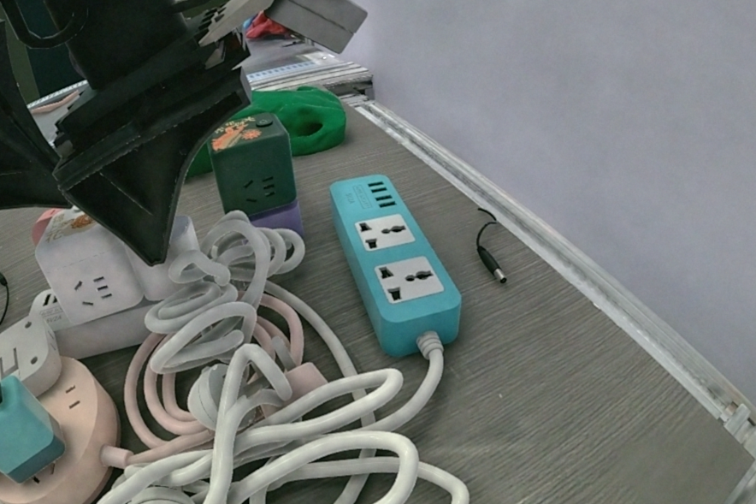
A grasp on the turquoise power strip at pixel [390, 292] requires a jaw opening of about 5.7 cm.
